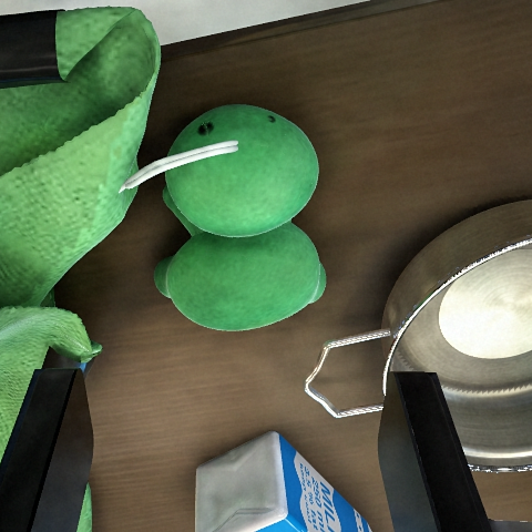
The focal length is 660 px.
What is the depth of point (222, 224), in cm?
17.0
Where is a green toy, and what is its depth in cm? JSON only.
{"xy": [269, 177], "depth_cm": 16.3}
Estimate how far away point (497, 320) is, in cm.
22.9
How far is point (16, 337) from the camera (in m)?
0.199
